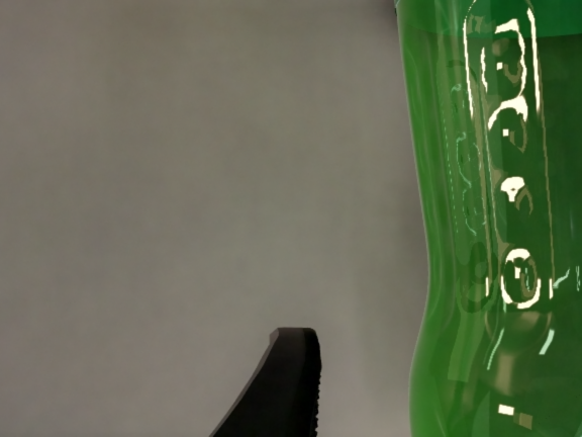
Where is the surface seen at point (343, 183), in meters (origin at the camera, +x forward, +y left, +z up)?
(0.173, -0.011, 0.007)

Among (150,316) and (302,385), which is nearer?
(302,385)

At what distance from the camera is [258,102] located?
172 mm

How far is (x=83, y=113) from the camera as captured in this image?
169 millimetres

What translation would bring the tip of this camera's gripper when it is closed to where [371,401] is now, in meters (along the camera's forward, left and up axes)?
(0.053, 0.030, -0.013)

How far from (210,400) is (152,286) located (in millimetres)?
27

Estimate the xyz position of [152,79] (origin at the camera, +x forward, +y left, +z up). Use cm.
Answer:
(17.0, 2.9, 2.9)

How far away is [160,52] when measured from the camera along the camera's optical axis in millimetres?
170

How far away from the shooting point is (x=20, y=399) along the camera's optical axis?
0.168 m

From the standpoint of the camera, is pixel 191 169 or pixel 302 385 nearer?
pixel 302 385

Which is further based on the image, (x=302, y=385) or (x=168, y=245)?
(x=168, y=245)

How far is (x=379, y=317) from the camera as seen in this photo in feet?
0.571

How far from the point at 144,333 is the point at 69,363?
17 mm

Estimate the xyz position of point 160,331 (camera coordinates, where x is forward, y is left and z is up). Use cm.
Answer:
(17.0, 2.7, -2.3)

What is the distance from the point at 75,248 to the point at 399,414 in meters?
0.076

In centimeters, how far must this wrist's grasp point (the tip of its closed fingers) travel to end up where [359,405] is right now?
6.4

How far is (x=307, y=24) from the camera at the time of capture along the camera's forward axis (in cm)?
17.3

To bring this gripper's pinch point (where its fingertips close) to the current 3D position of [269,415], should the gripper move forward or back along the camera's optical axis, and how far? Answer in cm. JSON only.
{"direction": "back", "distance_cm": 2.9}

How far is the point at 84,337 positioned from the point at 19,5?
6.9cm

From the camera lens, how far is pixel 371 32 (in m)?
0.174

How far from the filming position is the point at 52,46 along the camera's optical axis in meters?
0.168

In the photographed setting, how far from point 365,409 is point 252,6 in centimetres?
8.8

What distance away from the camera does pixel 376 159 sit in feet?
0.571

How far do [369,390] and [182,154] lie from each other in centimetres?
6.3
